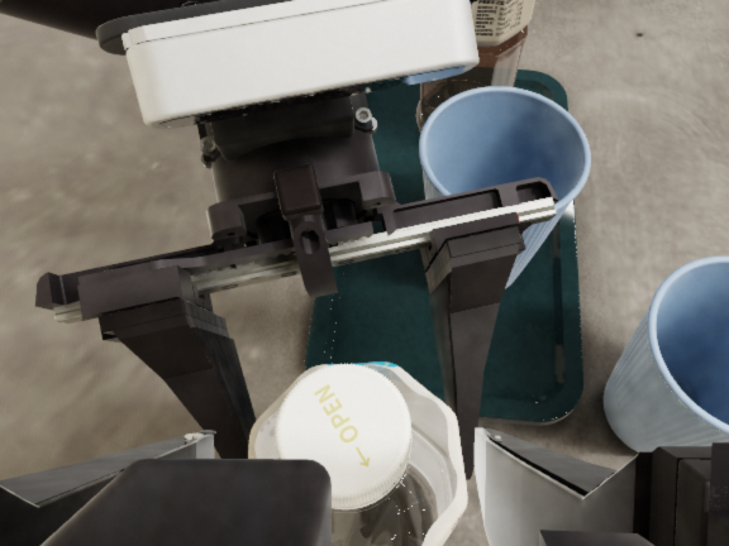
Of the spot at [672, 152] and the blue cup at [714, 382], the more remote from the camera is the spot at [672, 152].
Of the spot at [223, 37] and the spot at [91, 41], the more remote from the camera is the spot at [91, 41].
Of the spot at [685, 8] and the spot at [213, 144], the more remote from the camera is the spot at [685, 8].
